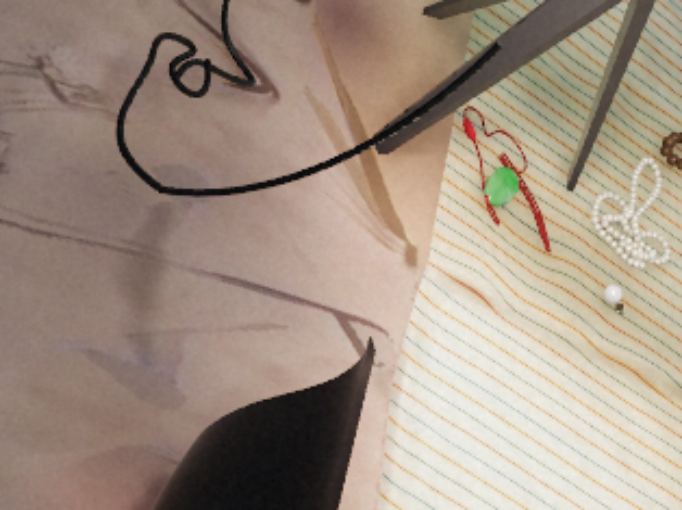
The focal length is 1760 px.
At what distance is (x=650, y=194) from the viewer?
3.148ft

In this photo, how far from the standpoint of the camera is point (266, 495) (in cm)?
62.6

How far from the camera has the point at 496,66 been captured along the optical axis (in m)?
0.82

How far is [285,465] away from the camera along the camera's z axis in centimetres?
63.0

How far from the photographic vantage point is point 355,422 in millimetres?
592

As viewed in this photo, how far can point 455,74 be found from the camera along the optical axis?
83.3cm

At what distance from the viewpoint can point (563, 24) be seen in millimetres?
803

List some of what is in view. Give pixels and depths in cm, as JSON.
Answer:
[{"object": "green jade pendant", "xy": [502, 179], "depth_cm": 88.7}, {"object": "white pearl necklace", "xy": [639, 246], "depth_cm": 93.5}]

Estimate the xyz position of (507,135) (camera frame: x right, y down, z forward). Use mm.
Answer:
(87, -62, 913)

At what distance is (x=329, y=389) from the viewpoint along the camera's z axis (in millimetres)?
642

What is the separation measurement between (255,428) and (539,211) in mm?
289

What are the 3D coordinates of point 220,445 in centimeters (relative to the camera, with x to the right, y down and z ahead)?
(-4.5, 7.2, 66.6)
